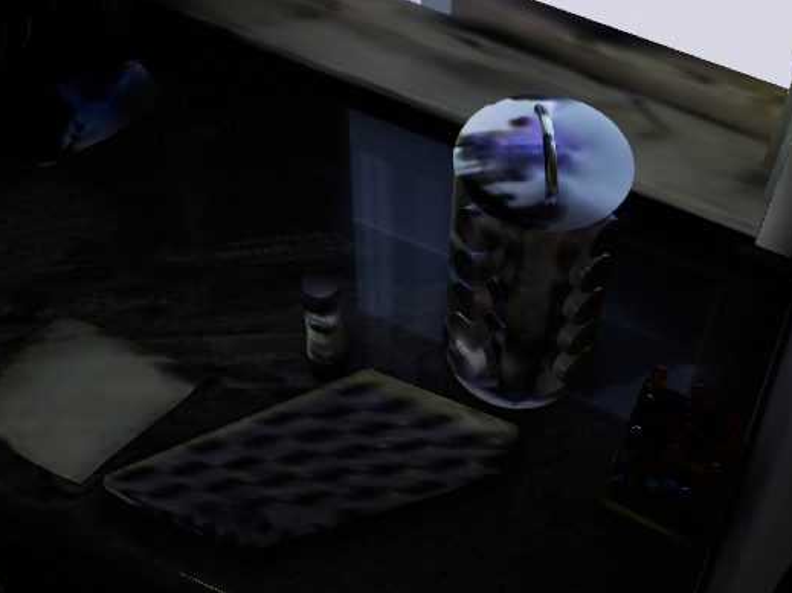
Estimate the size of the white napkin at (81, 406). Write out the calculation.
Real size ≈ 16.9 cm
Endpoints: (46, 469), (122, 336)
Size in pixels = sqrt((122 - 46)^2 + (469 - 336)^2) = 153 px
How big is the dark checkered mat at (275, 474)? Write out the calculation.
Real size ≈ 35.7 cm
Endpoints: (152, 513), (479, 411)
Size in pixels = sqrt((479 - 152)^2 + (513 - 411)^2) = 343 px
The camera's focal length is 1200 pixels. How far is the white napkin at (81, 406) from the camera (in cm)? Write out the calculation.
Distance from the camera = focal length * real size / size in pixels = 1200 * 16.9 / 153 = 132.5 cm
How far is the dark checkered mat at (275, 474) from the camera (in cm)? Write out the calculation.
Distance from the camera = focal length * real size / size in pixels = 1200 * 35.7 / 343 = 124.9 cm
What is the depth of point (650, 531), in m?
1.291
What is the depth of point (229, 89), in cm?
165.2
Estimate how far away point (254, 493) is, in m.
1.270
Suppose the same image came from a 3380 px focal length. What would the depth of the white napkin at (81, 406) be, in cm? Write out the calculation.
Distance from the camera = focal length * real size / size in pixels = 3380 * 16.9 / 153 = 373.3 cm
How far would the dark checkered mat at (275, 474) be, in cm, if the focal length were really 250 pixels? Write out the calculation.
Distance from the camera = focal length * real size / size in pixels = 250 * 35.7 / 343 = 26.0 cm
